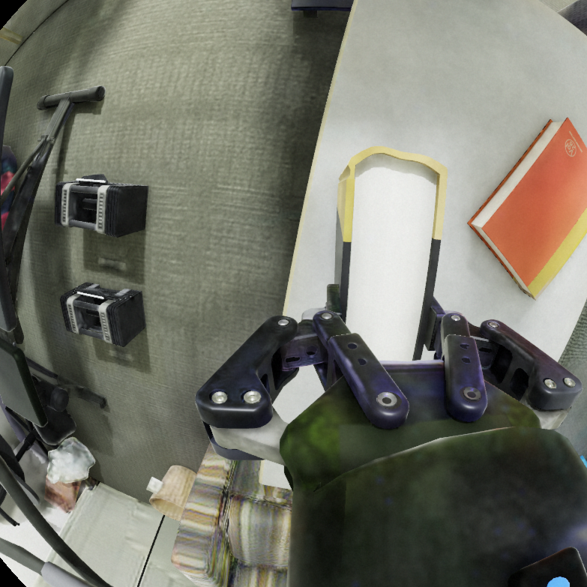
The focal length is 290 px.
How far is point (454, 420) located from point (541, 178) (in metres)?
0.393

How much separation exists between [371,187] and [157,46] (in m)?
1.047

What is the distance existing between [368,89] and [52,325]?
155.3 centimetres

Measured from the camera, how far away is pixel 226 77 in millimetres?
673

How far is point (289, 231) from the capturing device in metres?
0.818

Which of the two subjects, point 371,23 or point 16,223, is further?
point 16,223

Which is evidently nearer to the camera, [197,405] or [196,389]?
[197,405]

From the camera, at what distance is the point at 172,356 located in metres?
1.024

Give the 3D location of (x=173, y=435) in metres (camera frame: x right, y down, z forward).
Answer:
(-0.591, 0.668, 1.201)

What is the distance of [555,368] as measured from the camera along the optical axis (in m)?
0.076

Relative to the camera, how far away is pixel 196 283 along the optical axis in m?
0.906

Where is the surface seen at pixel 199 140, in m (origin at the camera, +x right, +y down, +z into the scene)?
(-0.290, -0.447, 0.749)

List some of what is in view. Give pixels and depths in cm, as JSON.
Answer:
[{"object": "red book", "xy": [568, 181], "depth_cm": 25.4}]

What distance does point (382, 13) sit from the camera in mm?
249

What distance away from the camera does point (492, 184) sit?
315 millimetres

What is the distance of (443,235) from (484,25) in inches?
13.82

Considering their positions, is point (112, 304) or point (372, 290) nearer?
point (372, 290)

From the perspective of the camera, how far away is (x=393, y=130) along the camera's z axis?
31.2 centimetres
